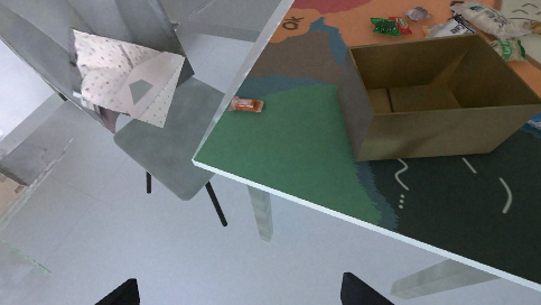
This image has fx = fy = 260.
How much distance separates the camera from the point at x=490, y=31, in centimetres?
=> 55.5 cm
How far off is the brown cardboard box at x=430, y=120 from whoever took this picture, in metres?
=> 0.349 m
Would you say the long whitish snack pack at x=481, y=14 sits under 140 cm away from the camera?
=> Yes
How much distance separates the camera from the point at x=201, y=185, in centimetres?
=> 82.7 cm
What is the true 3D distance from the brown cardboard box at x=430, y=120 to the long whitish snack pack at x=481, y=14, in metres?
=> 0.387 m
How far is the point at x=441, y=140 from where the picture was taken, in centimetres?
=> 38.7 cm
